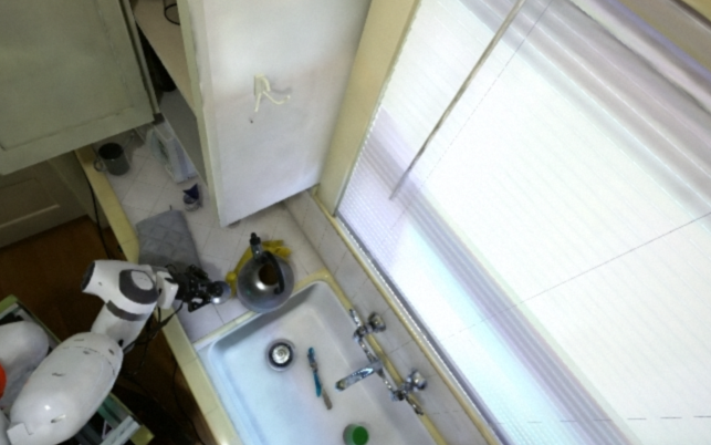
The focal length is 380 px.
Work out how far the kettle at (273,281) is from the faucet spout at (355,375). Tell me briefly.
Around 44.6 cm, point to point.
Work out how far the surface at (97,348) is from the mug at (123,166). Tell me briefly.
Around 93.8 cm, point to point.
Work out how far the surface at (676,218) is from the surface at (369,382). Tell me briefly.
Around 115.3 cm, point to point.
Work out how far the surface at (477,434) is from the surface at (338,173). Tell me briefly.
Around 79.5 cm, point to point.
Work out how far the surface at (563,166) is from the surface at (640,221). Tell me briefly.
Around 11.3 cm, point to point.
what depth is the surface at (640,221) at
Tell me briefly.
The surface at (640,221) sits about 47.7 cm away.
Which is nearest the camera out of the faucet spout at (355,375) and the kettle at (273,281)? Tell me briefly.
The faucet spout, it seems.
